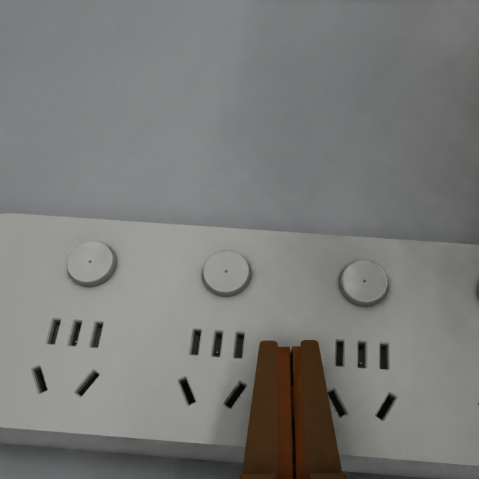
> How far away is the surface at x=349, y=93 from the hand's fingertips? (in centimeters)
Approx. 14.4 centimeters
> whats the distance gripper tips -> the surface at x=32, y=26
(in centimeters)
Approx. 21.4 centimeters
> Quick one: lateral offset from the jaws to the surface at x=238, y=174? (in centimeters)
1.8 centimeters left
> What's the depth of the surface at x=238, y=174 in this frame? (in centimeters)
Approx. 21.1 centimeters
